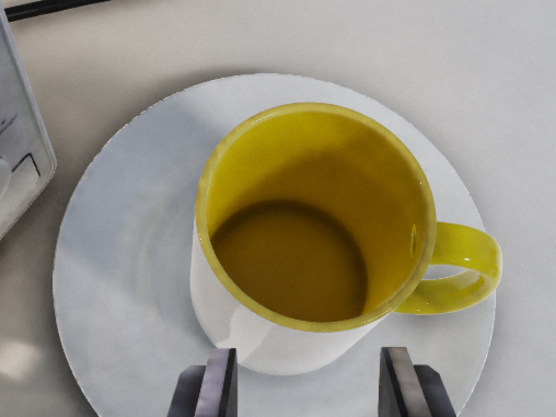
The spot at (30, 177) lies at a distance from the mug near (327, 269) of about 13.1 cm.
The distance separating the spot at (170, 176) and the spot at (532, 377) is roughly 18.6 cm.
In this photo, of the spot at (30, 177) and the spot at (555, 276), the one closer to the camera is the spot at (30, 177).
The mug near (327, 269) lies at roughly 34.8 cm from the camera.
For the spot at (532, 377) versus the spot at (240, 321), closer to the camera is the spot at (240, 321).
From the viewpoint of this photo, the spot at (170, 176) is 35.5 cm away.
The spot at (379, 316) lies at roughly 25.1 cm from the camera.
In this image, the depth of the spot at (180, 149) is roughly 35.7 cm.
